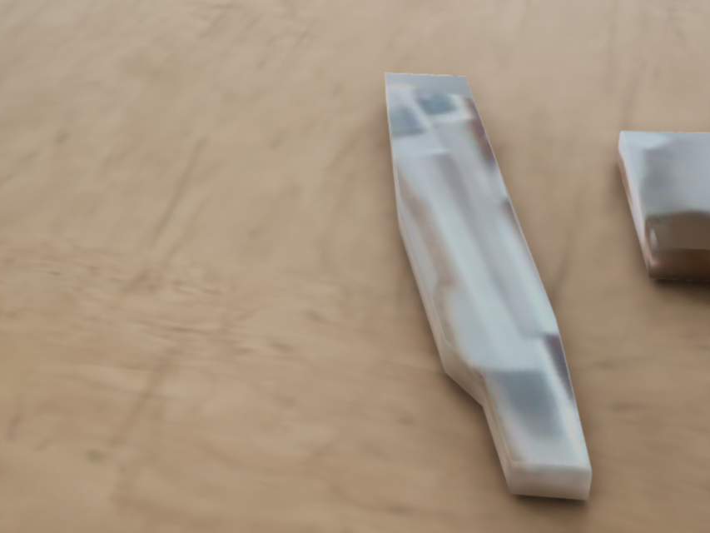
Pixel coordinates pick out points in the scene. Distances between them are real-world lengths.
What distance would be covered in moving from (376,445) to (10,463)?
9.4 centimetres

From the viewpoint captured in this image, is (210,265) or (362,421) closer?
(362,421)

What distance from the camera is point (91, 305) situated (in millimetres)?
302

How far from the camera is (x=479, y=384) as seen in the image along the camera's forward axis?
25.9 centimetres

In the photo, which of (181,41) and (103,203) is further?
(181,41)

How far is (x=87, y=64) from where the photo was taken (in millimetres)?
407

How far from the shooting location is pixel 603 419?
0.260 meters

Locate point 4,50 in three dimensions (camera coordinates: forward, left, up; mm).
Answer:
(419, 145, 90)

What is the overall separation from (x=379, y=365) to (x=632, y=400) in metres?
0.067

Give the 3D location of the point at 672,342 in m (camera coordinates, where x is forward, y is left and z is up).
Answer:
(0.278, -0.086, -0.021)

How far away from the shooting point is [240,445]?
26.0cm

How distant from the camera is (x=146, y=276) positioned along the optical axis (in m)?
0.310

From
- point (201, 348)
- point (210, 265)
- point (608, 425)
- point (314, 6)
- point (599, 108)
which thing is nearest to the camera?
point (608, 425)

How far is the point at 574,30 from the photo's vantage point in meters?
0.404

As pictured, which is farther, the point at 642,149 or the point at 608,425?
the point at 642,149

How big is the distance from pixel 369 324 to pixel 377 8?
0.608 feet

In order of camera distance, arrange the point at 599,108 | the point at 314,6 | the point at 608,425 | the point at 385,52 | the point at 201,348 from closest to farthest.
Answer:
1. the point at 608,425
2. the point at 201,348
3. the point at 599,108
4. the point at 385,52
5. the point at 314,6

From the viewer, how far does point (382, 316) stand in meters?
0.291

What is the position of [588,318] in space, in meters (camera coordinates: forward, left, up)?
(0.286, -0.066, -0.015)

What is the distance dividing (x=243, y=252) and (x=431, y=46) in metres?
0.136

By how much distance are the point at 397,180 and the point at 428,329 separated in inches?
2.17

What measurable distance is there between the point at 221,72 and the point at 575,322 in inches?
7.22

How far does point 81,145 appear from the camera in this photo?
365 mm
